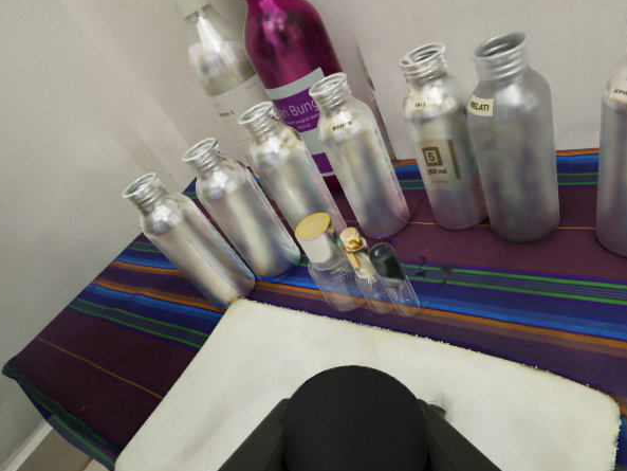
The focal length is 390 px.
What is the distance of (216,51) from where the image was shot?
0.436 metres

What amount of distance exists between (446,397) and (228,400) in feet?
0.577

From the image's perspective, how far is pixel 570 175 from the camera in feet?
1.103

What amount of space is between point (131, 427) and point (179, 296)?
162 millimetres

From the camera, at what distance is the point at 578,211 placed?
11.93 inches

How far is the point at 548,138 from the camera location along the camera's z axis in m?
0.251

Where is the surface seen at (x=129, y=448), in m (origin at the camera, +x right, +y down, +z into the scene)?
(-0.153, 0.178, 0.327)

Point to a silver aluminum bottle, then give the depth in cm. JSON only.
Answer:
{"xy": [232, 277], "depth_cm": 40.4}

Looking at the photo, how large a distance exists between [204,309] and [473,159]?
0.320m

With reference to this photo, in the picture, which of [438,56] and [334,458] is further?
[438,56]

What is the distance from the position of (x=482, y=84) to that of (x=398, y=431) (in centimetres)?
24.4

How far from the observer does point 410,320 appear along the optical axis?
30.1cm

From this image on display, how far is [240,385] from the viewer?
321mm

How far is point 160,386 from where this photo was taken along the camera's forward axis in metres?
0.379

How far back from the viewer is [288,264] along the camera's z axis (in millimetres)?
412

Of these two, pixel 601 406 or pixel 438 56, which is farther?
pixel 438 56

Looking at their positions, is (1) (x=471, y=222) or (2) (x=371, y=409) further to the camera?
(1) (x=471, y=222)

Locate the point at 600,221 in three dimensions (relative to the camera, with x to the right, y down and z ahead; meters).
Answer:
(0.204, -0.010, 0.263)
